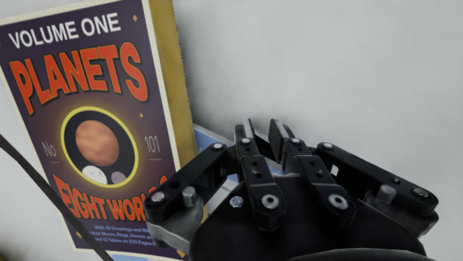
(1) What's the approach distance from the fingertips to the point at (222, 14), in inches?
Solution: 0.7
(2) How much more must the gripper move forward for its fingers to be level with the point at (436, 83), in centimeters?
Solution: 0.6
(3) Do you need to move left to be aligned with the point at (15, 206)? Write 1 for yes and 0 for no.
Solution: 1
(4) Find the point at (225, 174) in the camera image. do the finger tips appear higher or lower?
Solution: higher
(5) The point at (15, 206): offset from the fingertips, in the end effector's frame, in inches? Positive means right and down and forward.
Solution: [-10.6, 3.9, 0.4]
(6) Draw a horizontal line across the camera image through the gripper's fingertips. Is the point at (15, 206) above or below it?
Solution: below
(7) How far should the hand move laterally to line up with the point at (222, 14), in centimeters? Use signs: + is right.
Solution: -3.0
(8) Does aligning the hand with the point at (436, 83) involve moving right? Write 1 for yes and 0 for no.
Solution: 1
